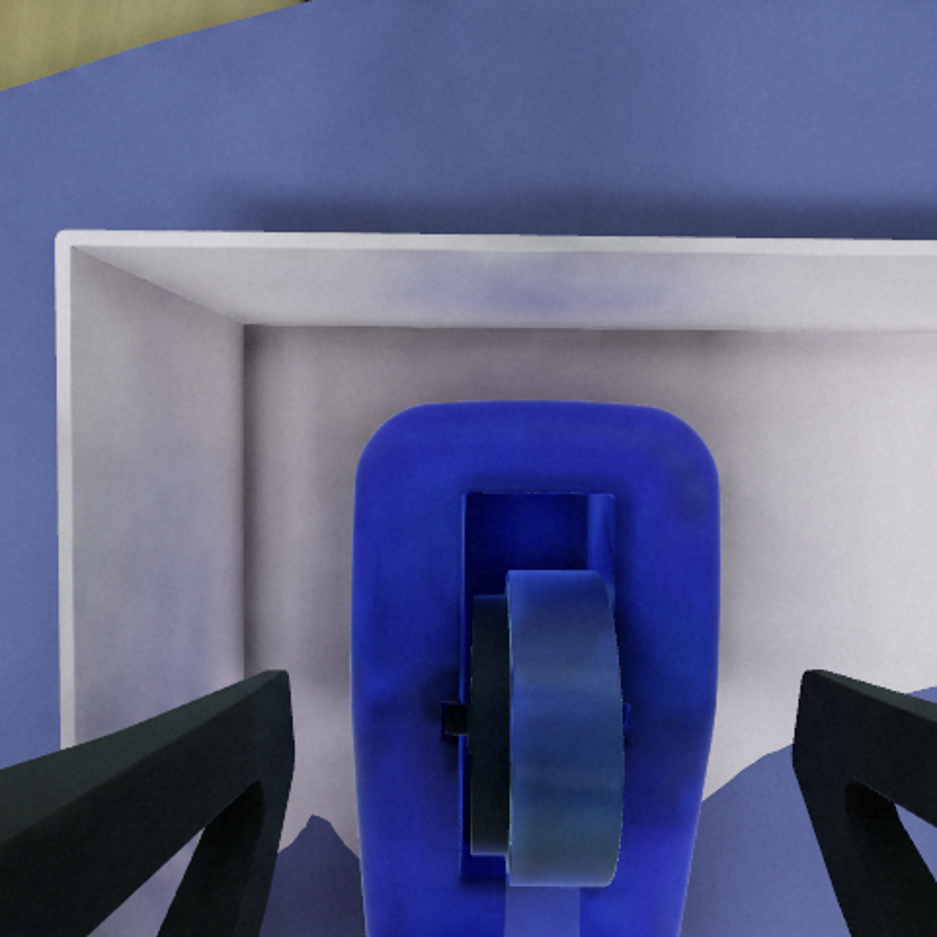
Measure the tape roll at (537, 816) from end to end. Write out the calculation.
True span ≈ 3.8 cm
Edge pixels: (534, 570), (534, 885)
Span in the image = 885 - 570 = 315 px
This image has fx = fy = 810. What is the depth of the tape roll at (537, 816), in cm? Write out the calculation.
Depth = focal length * true span / span in the image = 810 * 3.8 / 315 = 9.8 cm
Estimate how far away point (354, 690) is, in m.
0.112
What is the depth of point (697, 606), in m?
0.108
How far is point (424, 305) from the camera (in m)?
0.131
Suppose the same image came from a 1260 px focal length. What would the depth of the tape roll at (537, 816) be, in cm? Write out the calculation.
Depth = focal length * true span / span in the image = 1260 * 3.8 / 315 = 15.2 cm
